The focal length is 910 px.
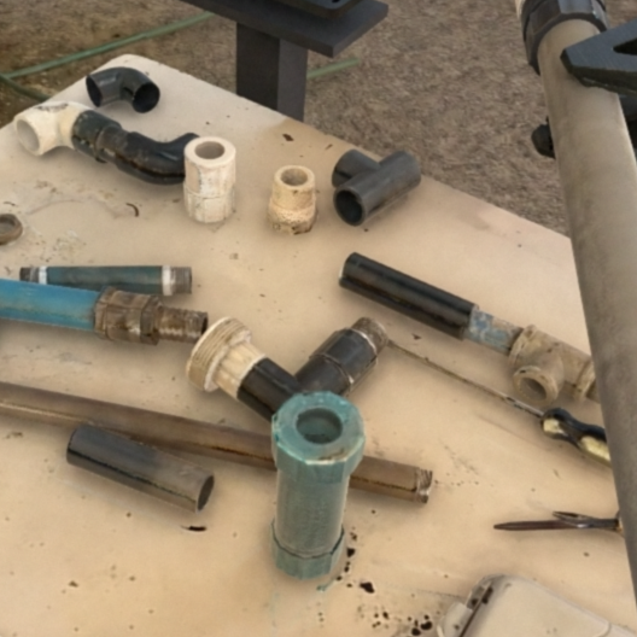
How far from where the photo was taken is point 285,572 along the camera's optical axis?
1.648ft

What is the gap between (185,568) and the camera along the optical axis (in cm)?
50.1

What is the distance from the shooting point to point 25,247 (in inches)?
26.93

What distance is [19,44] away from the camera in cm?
211.6

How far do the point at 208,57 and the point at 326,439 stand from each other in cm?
184.6

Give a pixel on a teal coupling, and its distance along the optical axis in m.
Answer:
(305,536), 0.472 m

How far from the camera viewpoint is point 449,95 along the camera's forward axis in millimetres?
2157

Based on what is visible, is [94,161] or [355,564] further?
[94,161]

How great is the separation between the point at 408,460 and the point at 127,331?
203 millimetres

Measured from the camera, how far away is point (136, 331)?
0.598 m

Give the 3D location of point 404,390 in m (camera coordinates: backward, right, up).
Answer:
(-0.609, 0.057, -0.049)

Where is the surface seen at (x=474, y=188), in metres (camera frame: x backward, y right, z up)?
(-1.939, 0.318, 0.261)

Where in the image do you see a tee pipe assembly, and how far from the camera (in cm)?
[411,296], 63.7 cm

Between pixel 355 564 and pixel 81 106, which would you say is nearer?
pixel 355 564

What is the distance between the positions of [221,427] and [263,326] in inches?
4.47

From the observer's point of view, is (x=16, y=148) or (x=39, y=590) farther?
(x=16, y=148)

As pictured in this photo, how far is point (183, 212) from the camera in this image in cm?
72.5

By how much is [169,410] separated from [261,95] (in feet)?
1.740

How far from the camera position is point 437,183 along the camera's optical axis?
771 millimetres
